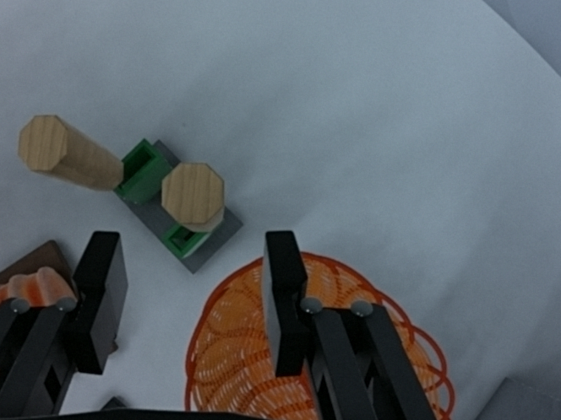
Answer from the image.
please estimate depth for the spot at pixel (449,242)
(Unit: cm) 29 cm
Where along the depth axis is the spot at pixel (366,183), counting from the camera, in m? 0.28 m
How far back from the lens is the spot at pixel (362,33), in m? 0.29 m
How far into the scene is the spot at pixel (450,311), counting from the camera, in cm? 29 cm
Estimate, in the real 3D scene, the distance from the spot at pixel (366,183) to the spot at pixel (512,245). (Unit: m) 0.13 m
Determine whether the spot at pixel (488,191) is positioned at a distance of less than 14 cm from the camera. no
